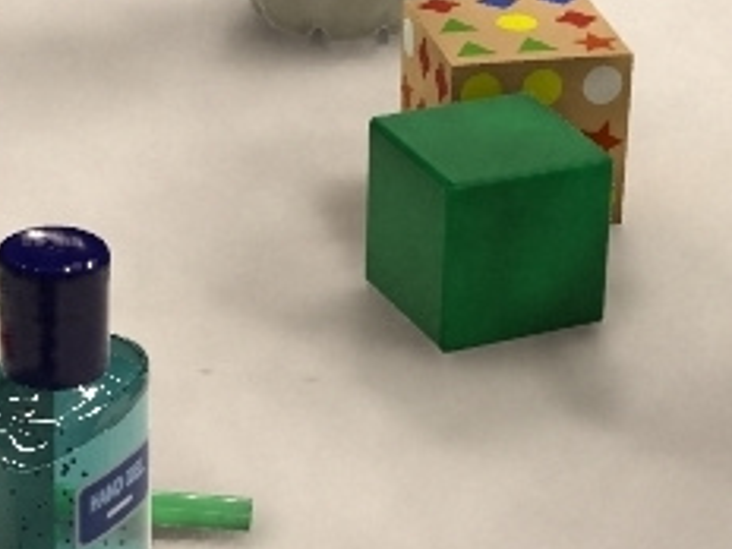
* **the point at (x=702, y=42) camera depth:** 108.2 cm
* **estimated 3D distance, the green block at (x=506, y=212) to the point at (x=638, y=395):** 5.9 cm
* **farther target (the point at (x=638, y=395), the point at (x=130, y=512)):** The point at (x=638, y=395)
* **the green block at (x=506, y=212) depth (from camera):** 86.6 cm
* **the point at (x=446, y=351) → the point at (x=130, y=512) length:** 20.1 cm
* **camera-to-point at (x=320, y=364) distance:** 87.1 cm
* **the point at (x=282, y=478) camera distance:** 81.7 cm
